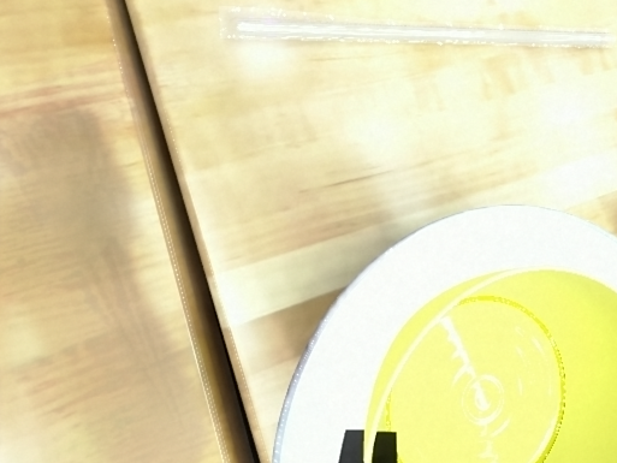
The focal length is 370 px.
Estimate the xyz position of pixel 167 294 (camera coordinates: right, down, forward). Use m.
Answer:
(-0.058, 0.027, 0.200)

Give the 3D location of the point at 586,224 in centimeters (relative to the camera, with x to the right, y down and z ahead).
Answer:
(11.3, -0.3, 12.3)

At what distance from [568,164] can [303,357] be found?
0.20 metres

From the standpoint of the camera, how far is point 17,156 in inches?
7.86

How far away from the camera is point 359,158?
19.9 centimetres

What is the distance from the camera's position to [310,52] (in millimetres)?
198

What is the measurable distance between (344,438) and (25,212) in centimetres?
17.2

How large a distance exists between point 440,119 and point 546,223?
3.73 inches

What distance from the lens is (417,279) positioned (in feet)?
0.53

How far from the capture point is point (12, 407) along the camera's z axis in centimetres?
20.1

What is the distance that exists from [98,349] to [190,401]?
48 mm

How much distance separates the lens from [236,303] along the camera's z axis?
0.20m

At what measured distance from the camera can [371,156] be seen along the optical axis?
199mm

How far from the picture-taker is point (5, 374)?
0.660ft
